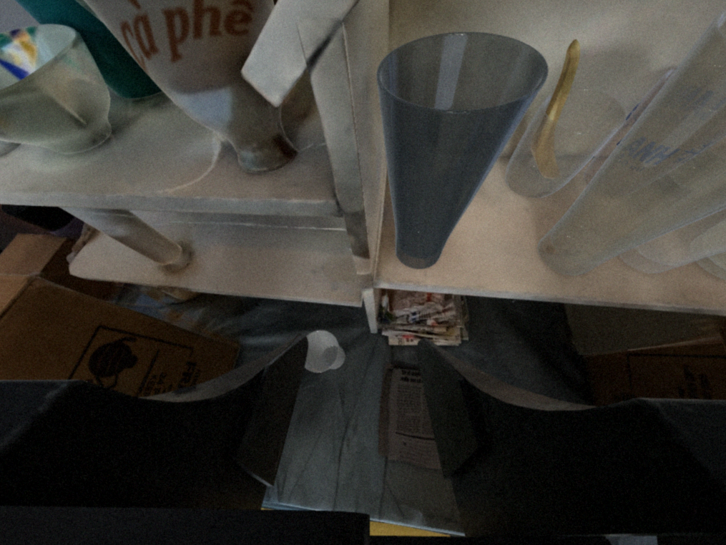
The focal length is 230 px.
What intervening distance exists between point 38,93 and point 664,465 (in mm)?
301

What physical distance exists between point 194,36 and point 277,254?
306 millimetres

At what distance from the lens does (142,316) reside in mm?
290

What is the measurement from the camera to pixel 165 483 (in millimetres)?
46

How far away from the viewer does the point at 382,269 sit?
0.259 m

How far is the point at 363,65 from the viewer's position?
0.352ft

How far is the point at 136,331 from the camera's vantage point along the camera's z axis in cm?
28.3

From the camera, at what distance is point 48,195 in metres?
0.171

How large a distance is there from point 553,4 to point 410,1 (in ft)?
0.410

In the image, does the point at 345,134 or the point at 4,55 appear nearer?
the point at 345,134

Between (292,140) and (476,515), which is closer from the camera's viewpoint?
(476,515)

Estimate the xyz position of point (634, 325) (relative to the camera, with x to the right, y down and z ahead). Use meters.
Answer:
(0.413, 0.081, 0.344)

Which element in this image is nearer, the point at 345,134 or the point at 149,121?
the point at 345,134

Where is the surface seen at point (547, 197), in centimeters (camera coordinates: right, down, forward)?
(23.3, -9.5, 28.4)

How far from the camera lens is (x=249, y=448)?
0.074 m

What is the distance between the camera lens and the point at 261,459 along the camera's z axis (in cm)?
8.3

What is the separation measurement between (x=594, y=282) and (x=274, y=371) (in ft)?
1.007
